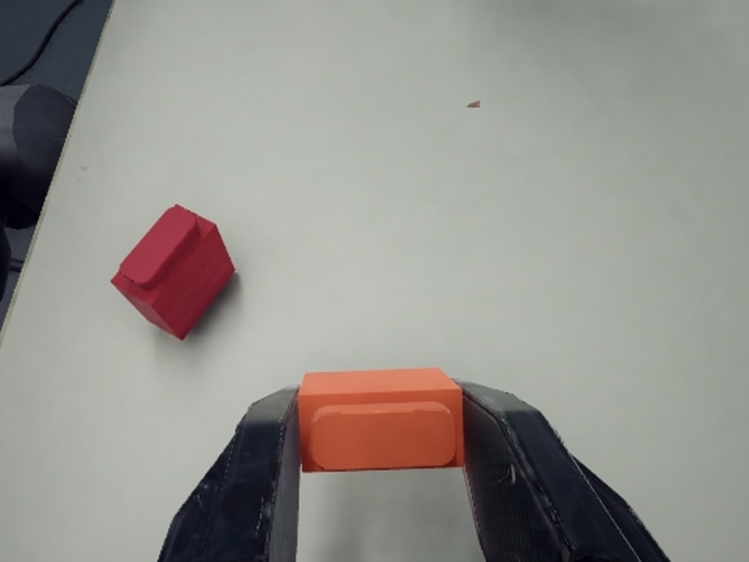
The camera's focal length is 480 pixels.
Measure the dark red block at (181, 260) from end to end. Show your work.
Real size ≈ 3.7 cm
Endpoints: (141, 315), (211, 222)
Apparent size = √((211 - 141)² + (315 - 222)²) = 116 px
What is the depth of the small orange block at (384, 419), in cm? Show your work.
Real size ≈ 3.1 cm
Endpoints: (299, 422), (462, 417)
Apparent size = √((462 - 299)² + (422 - 417)²) = 163 px
Distance from the camera = focal length × real size / apparent size = 480 × 3.1 / 163 = 9.1 cm
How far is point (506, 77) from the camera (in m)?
0.203
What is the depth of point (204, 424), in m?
0.148
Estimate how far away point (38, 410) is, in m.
0.151
